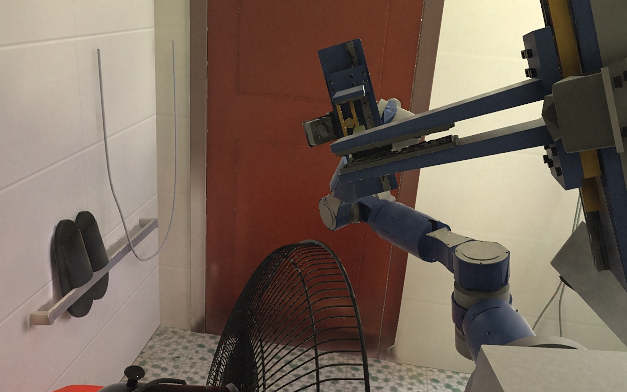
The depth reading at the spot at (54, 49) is 1.4 m.
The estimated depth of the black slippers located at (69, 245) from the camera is 1.5 m.
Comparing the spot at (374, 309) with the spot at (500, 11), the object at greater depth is the spot at (374, 309).
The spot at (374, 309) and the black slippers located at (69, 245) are 1.1 m apart.
